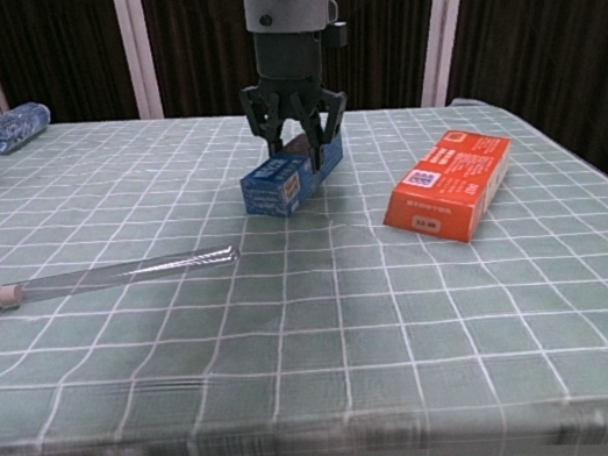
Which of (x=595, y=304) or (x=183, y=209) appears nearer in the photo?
(x=595, y=304)

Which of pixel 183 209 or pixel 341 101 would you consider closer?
pixel 341 101

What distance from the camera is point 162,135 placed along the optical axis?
78.2cm

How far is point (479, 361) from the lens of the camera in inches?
11.58

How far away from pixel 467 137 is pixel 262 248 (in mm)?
327

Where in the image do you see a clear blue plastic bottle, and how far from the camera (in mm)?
(22,121), 771 mm

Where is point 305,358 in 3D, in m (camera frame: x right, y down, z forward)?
(0.002, 0.094, 0.310)

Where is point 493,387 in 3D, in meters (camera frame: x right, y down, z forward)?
(0.126, 0.106, 0.275)

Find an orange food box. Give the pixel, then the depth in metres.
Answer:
(426, 200), 0.424 metres

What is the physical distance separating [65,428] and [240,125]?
63.1cm

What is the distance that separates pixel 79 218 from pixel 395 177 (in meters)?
0.397

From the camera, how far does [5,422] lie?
28.7cm

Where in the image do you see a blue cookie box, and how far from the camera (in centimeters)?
(284,196), 47.8 centimeters

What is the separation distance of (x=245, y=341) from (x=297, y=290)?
71 millimetres

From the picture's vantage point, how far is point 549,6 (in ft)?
2.519

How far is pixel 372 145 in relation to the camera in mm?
678

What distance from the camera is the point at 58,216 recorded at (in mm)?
528

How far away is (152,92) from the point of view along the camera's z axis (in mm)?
1024

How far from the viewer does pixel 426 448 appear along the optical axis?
27.0 centimetres

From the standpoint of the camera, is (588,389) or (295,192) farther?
(295,192)

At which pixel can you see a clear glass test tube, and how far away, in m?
[40,285], 0.380 m
